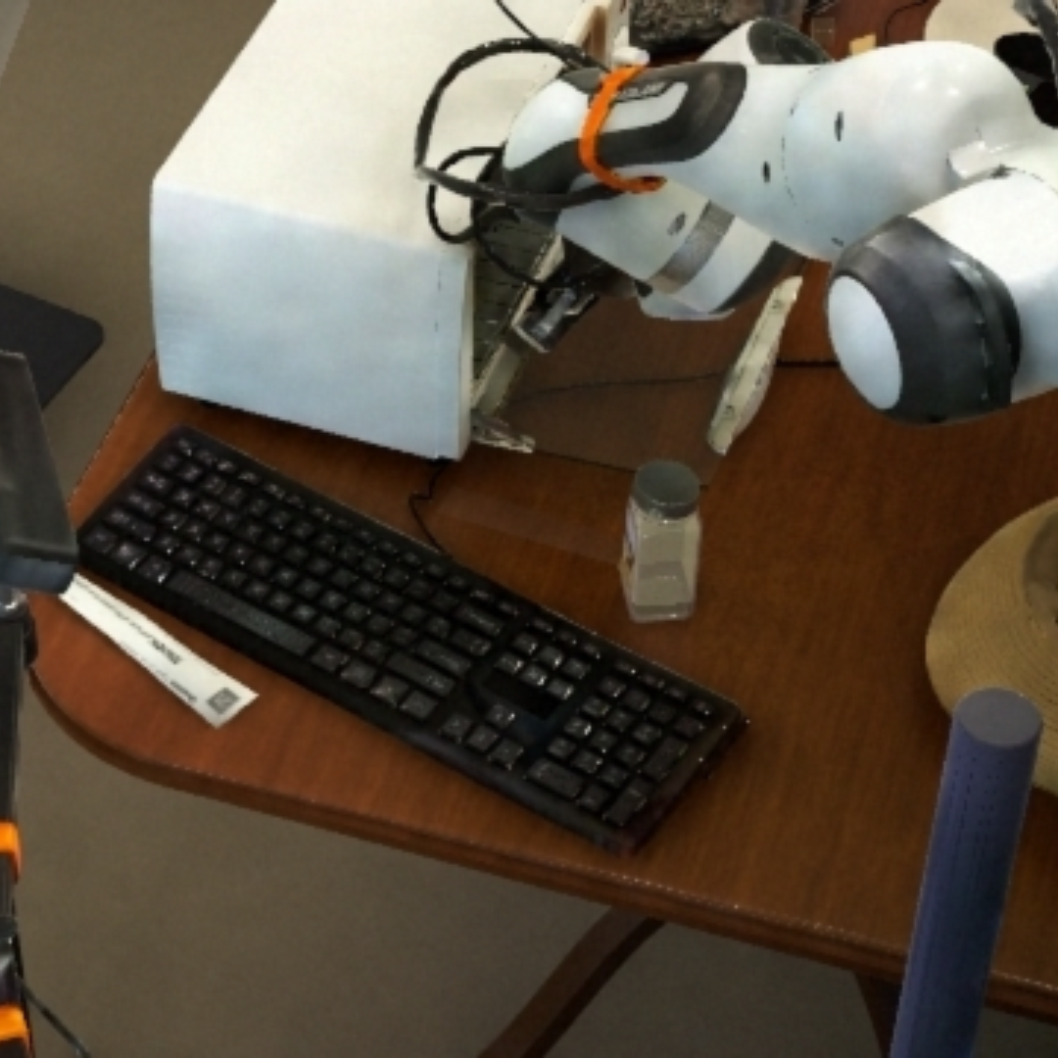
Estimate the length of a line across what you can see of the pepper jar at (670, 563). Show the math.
Actual span: about 5.5 cm
Endpoints: (620, 558), (699, 567)
Span in the image = sqrt((699 - 620)^2 + (567 - 558)^2) = 80 px
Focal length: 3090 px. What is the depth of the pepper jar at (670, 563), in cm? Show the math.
Depth = focal length * actual span / span in the image = 3090 * 5.5 / 80 = 212.4 cm
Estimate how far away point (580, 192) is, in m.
1.815
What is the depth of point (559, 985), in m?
2.594
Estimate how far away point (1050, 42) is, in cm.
139.2
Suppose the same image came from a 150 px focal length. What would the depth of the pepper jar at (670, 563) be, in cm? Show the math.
Depth = focal length * actual span / span in the image = 150 * 5.5 / 80 = 10.3 cm
